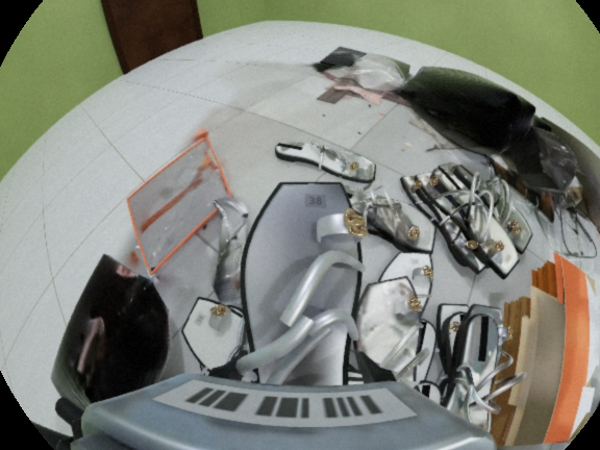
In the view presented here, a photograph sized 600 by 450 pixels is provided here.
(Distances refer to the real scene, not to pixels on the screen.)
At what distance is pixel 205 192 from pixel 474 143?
27.76 inches

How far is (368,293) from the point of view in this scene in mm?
313

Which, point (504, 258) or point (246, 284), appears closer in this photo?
point (246, 284)

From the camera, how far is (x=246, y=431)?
1.5 centimetres

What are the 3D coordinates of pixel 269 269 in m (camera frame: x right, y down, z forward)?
(-0.021, 0.030, 0.159)

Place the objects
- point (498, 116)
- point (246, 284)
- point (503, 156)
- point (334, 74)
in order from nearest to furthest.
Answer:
1. point (246, 284)
2. point (498, 116)
3. point (503, 156)
4. point (334, 74)

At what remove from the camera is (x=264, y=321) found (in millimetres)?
145

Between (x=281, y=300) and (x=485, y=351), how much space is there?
287 millimetres

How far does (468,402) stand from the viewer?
0.534 ft

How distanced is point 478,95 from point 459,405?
0.706 metres

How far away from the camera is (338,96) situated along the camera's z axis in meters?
0.748

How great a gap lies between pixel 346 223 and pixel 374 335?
0.203m

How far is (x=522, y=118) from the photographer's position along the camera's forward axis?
38.4 cm

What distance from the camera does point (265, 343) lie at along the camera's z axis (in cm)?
13.9

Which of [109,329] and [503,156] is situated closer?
[109,329]

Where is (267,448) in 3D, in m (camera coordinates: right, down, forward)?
(-0.003, 0.018, 0.013)

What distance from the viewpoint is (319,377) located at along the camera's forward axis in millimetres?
126

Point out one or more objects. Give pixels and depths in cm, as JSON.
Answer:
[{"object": "sandal", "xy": [334, 164], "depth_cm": 52.5}, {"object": "translucent plastic bag", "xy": [378, 80], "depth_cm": 74.4}, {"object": "big black plastic bag", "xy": [448, 108], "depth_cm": 53.3}]
